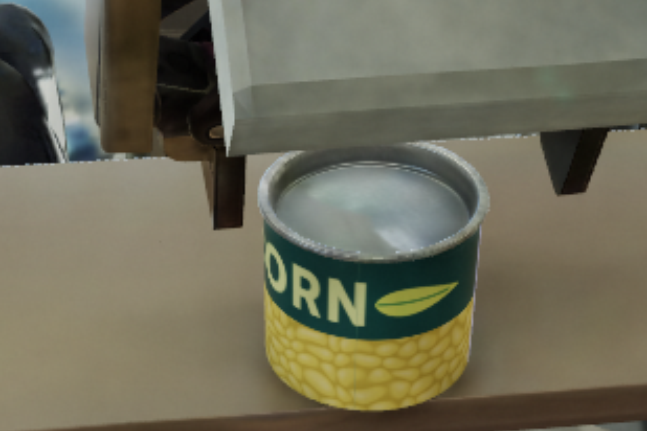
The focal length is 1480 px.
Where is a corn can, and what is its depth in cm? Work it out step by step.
Position in the image: (398, 273)
Edges: (264, 284), (477, 272)
Apparent span = sqrt((477 - 264)^2 + (284 - 272)^2) = 213 px
Actual span ≈ 6.2 cm
Distance = focal length * actual span / apparent span = 1480 * 6.2 / 213 = 43.1 cm
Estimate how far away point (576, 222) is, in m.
0.51
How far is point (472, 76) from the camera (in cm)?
18.7
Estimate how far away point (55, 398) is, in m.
0.44
